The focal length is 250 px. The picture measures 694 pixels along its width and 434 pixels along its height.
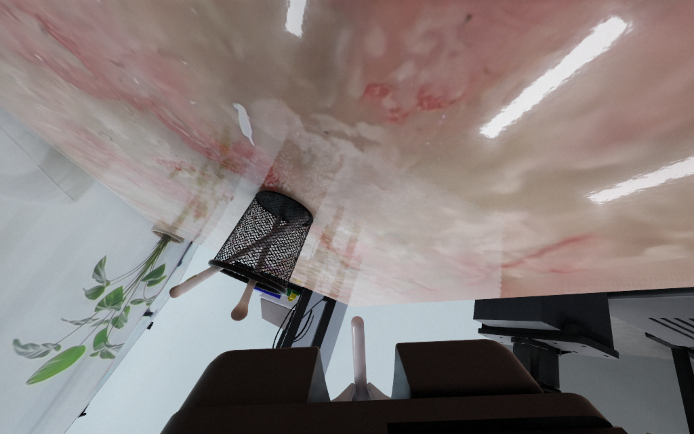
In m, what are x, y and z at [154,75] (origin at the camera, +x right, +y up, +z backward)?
(-0.138, 0.102, -0.178)

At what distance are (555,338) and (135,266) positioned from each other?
105.4 centimetres

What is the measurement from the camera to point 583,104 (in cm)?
10.5

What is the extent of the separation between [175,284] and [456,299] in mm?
1090

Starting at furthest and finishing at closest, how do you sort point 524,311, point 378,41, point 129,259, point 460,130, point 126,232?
point 129,259 > point 126,232 > point 524,311 > point 460,130 > point 378,41

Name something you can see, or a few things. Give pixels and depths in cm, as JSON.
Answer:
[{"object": "white brush", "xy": [357, 353], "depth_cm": 12.1}, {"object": "black mesh holder", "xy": [282, 207], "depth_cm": 30.8}]

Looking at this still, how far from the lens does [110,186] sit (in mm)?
531

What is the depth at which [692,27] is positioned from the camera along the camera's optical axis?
7.7cm

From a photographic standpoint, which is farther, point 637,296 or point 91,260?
point 91,260

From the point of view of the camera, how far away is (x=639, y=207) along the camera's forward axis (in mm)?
139

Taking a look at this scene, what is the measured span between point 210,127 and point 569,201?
26.9cm

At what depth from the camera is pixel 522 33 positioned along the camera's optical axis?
9.1 cm

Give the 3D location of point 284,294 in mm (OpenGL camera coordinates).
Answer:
(-68, -84, -266)

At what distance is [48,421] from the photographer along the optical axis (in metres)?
0.698

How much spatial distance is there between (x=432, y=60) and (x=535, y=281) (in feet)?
0.849

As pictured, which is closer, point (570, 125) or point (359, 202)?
point (570, 125)

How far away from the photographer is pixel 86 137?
0.327 metres

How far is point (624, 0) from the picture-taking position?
0.251ft
